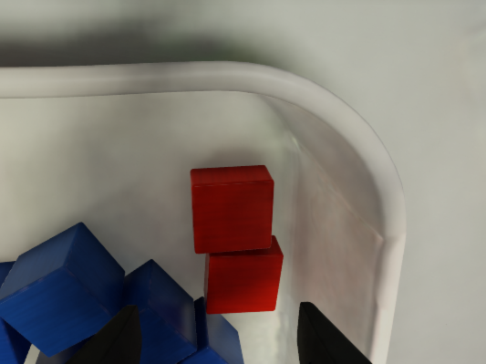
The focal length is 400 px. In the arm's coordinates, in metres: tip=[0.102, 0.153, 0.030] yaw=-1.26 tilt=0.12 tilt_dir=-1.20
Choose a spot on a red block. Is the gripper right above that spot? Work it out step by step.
Red block: at (222, 192)
Spot straight below the gripper: (204, 221)
Offset right in the image: about 0.007 m
Offset up in the image: about 0.012 m
Image right, in the arm's axes = (cos(yaw), sin(yaw)) = (cos(-1.26), sin(-1.26)) = (0.306, -0.952)
Image up, in the arm's axes = (-sin(yaw), cos(yaw)) = (0.952, 0.306)
Move = offset right * image right + offset up * image up = 0.007 * (0.306, -0.952) + 0.012 * (0.952, 0.306) = (0.014, -0.003) m
Target = tip + move = (0.102, 0.153) + (0.014, -0.003) = (0.116, 0.150) m
Length of the move = sqrt(0.014^2 + (-0.003)^2) = 0.014 m
Lined up (within 0.02 m)? 0.014 < 0.02, so yes
